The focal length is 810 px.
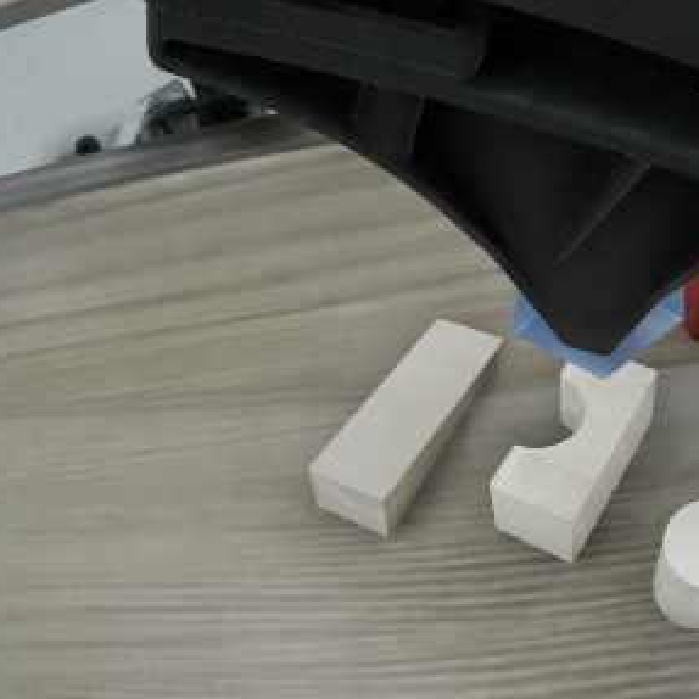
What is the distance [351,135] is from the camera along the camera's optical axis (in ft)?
0.404

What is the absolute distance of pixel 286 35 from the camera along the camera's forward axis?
0.345 feet

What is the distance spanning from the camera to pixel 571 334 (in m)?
0.176

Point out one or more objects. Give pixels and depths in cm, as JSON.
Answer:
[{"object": "wooden block", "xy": [529, 500], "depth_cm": 22.8}]

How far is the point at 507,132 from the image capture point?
0.132m

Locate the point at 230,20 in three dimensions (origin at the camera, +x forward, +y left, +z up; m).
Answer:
(0.105, 0.017, 0.045)

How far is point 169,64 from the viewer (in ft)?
0.371

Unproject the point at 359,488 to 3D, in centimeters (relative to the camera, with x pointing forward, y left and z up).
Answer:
(25.5, -0.3, -4.4)

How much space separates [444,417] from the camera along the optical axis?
275 mm

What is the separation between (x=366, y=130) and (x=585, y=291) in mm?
64

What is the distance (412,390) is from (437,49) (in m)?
0.194

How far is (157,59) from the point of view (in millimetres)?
113

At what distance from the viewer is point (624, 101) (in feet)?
0.361

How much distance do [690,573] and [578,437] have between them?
0.183 feet
